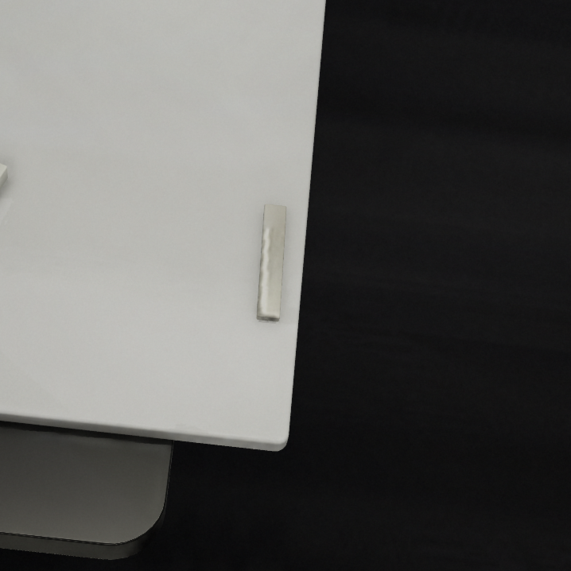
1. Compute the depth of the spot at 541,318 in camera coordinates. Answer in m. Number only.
1.763
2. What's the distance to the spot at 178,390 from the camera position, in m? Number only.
0.656
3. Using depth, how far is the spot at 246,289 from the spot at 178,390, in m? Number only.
0.057
